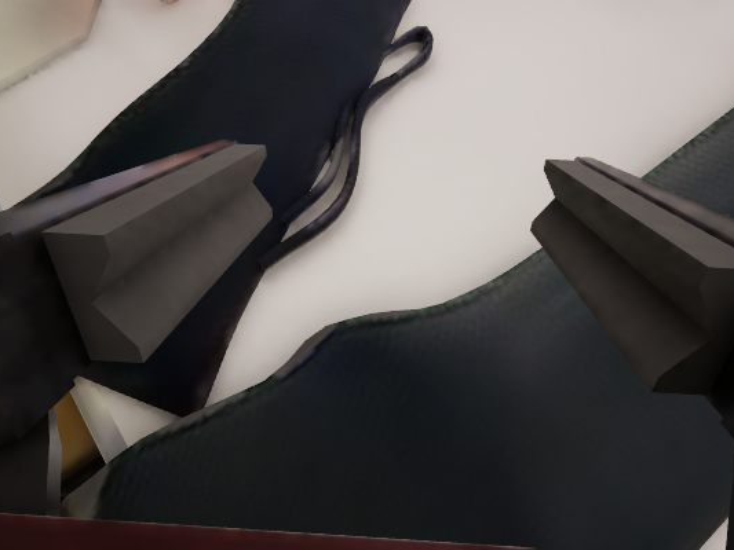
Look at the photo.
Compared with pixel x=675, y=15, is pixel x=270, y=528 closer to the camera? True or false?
True
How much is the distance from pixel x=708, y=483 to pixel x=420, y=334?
Approx. 4.6 inches
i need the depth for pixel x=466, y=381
Approx. 5.8 inches
